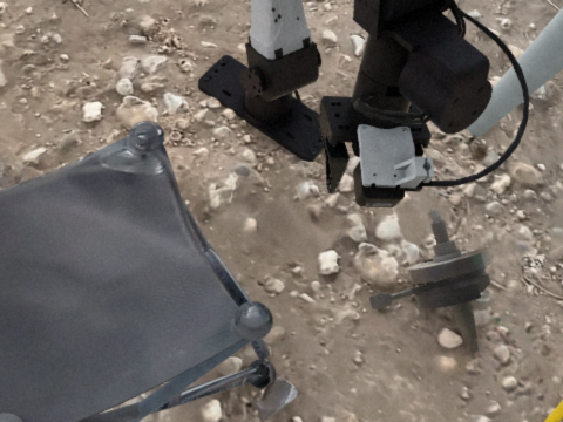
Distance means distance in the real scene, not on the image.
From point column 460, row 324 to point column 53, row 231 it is 48.5 cm.
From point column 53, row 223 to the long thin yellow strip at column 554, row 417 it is 60.5 cm.
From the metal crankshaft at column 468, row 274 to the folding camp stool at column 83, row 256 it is 45.7 cm.
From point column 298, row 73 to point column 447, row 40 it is 30.8 cm.
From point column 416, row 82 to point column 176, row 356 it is 33.2 cm.
